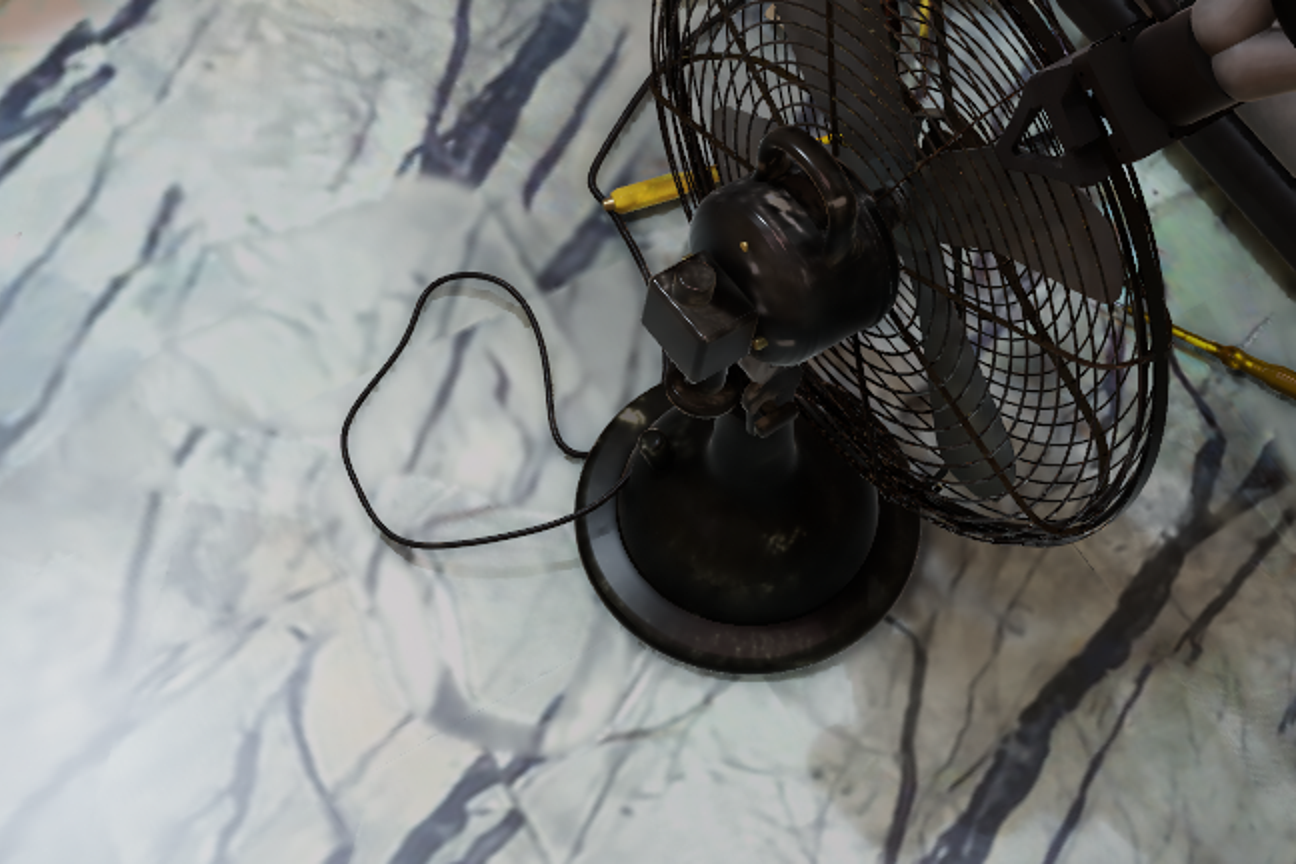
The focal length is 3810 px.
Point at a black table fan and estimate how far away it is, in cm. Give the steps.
Position in the image: (741, 475)
Edges: (644, 306), (1167, 388)
Apparent size = √((1167 − 644)² + (388 − 306)²) = 529 px
Physical size ≈ 30.8 cm
Distance from the camera = focal length × physical size ÷ apparent size = 3810 × 30.8 ÷ 529 = 221.8 cm
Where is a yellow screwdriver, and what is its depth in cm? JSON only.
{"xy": [619, 201], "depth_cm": 267.1}
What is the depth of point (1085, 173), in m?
2.04
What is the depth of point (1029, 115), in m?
2.06
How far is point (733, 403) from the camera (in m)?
2.29
